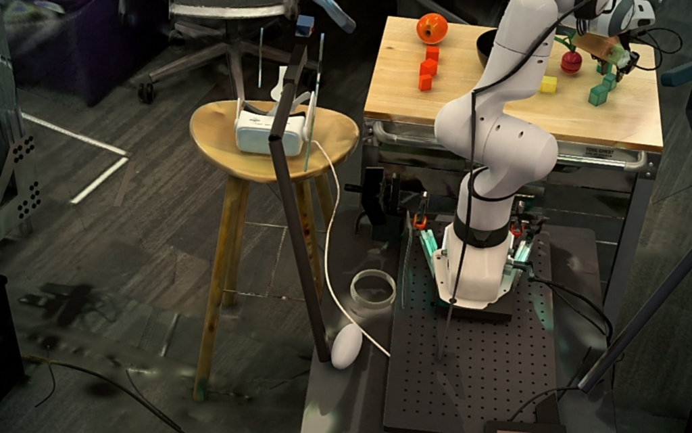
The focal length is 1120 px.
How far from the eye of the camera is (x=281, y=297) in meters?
2.949

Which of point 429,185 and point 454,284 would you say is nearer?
point 454,284

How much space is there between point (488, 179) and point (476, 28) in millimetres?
876

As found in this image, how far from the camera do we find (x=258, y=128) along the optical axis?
2.669m

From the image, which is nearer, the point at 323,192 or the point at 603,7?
the point at 603,7

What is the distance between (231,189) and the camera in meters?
2.775

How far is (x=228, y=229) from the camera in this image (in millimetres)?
2841

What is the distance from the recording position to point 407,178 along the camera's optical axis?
9.098ft

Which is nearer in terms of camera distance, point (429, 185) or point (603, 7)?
point (603, 7)

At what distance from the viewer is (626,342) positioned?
2176 millimetres

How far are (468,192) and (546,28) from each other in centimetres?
34.8

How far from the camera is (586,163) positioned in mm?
2598

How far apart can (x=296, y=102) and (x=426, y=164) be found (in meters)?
0.353

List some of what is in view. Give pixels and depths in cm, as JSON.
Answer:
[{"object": "toy fruit", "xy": [433, 27], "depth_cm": 286.3}, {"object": "wooden stool", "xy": [236, 162], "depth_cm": 269.5}, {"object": "white computer mouse", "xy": [344, 342], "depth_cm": 223.7}]

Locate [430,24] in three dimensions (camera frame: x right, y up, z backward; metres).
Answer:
(0.217, 0.493, -2.864)

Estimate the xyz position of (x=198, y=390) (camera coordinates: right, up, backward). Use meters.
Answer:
(-0.416, -0.488, -3.148)

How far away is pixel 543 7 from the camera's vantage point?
2075mm

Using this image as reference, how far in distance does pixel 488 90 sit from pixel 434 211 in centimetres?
72.0
